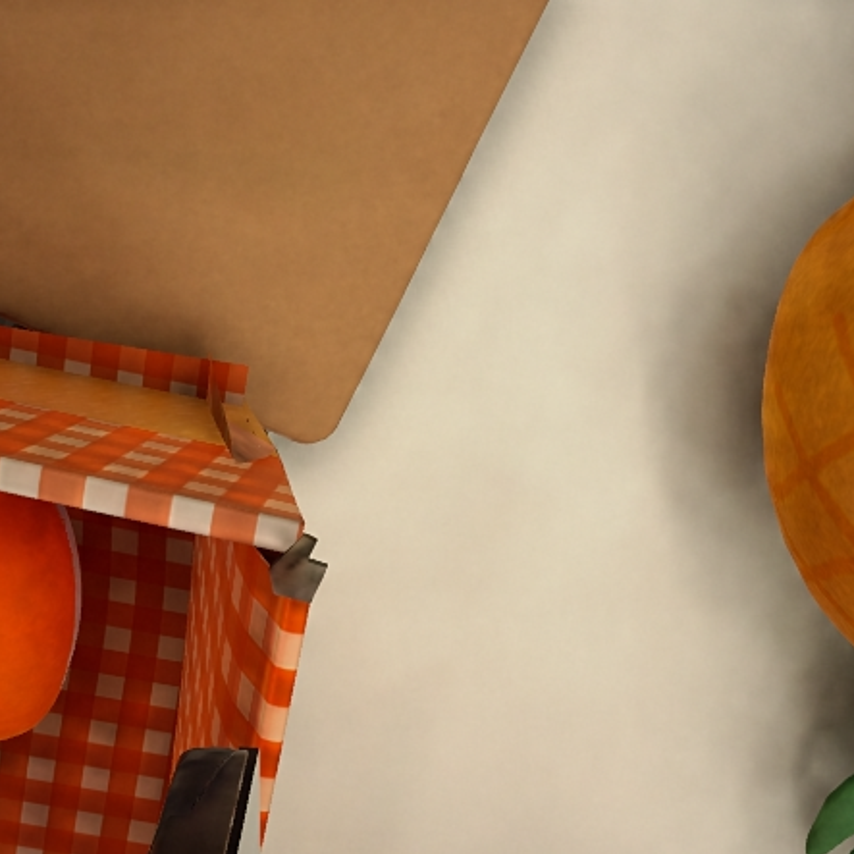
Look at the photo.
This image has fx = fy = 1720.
Camera distance of the point at (558, 853) in mm? Roughly 372mm.
Camera distance of the point at (799, 644) in mm? Roughly 357mm.
Camera distance of the point at (498, 745) in mm? Roughly 360mm.
In the wrist image, what vertical offset does the point at (558, 853) have from the end effector's pointing axis in mm? Approximately 103mm down.
In order to align with the point at (799, 644), should the arm translate left or right? Right, no doubt.
